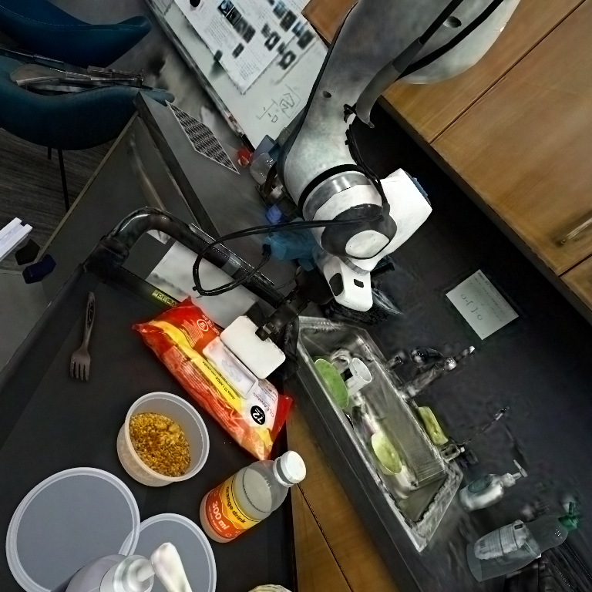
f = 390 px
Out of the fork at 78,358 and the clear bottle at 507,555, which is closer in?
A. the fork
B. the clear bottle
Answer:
A. the fork
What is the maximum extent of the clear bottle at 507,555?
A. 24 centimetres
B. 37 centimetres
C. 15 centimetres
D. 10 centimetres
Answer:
A. 24 centimetres
